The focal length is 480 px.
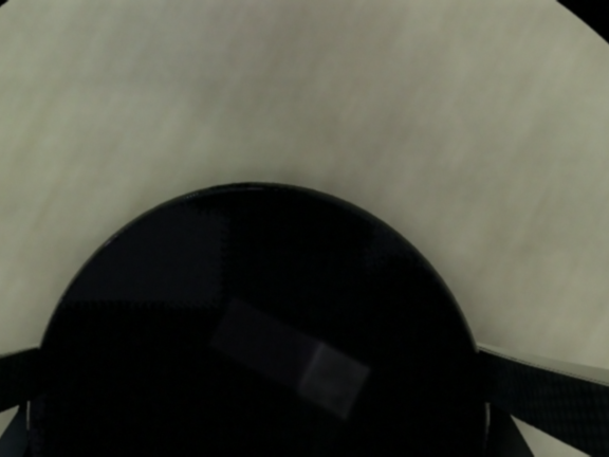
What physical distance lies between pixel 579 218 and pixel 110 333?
4.69 inches

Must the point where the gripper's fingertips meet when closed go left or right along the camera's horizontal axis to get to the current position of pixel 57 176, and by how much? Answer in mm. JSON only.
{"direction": "left", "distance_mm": 57}

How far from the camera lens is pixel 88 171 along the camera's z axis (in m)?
0.127

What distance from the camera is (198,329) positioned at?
86 millimetres

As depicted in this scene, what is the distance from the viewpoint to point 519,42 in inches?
5.29

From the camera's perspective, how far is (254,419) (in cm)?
8.5

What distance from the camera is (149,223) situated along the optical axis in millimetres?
87

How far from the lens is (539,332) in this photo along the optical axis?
0.425 ft

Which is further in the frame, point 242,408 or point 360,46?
point 360,46

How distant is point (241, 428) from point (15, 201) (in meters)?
0.089

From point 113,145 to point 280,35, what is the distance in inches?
2.14

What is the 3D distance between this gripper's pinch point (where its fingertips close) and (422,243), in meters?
0.056

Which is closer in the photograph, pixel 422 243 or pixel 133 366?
pixel 133 366

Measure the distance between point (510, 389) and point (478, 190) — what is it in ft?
0.215

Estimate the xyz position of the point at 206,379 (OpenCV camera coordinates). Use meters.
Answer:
(-0.017, 0.027, 0.085)

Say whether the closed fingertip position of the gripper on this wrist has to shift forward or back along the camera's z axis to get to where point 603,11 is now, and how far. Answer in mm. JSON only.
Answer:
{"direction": "back", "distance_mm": 86}

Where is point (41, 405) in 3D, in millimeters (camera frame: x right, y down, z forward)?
(-47, 32, 84)

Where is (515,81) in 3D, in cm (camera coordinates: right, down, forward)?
(5.7, -4.0, 13.4)

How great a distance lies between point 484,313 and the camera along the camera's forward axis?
0.424 feet

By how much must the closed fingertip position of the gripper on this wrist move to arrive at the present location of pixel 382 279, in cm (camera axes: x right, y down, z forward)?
(2.3, -2.0, -1.4)

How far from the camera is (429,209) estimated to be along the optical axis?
0.130 meters

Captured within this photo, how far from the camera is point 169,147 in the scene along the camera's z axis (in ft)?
0.422

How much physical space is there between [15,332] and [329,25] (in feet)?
0.385

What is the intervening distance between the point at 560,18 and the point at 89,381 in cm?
14.6
